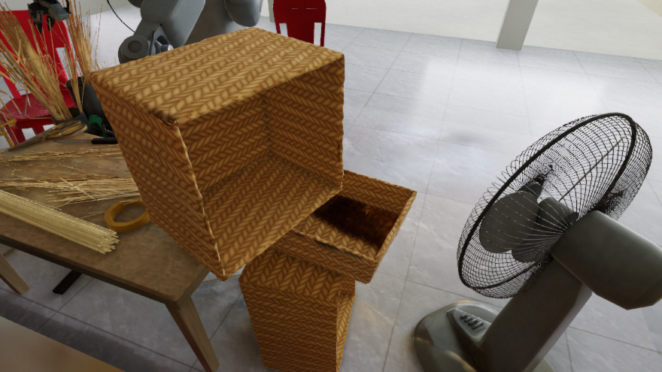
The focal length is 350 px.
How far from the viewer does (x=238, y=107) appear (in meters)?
0.764

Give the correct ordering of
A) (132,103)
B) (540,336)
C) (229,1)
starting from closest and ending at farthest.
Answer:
(132,103) < (540,336) < (229,1)

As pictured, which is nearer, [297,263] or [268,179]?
[297,263]

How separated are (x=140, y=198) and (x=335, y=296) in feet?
1.770

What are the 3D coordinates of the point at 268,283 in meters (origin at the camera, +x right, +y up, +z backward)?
(-0.131, -0.205, -0.722)

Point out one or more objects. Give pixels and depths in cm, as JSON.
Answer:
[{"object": "sticks", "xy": [64, 112], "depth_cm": 137.8}, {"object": "grey fan", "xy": [466, 340], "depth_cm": 92.8}, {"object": "woven basket", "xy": [294, 320], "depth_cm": 77.0}, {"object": "red seat", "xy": [302, 24], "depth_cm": 215.5}]

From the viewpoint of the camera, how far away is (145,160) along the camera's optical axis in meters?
0.548

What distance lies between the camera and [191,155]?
2.359 feet

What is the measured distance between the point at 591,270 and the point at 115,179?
3.499 ft

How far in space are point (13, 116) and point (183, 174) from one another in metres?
1.529

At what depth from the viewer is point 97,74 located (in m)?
0.525

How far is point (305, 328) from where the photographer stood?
77.8 cm

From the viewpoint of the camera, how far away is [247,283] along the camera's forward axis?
0.729 metres

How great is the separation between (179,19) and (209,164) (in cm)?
31.2

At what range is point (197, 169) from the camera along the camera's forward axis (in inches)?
29.33

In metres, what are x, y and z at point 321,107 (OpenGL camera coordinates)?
(-0.020, 0.160, -0.706)

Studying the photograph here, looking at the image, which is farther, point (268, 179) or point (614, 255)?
point (268, 179)

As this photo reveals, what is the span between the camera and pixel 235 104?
756 millimetres
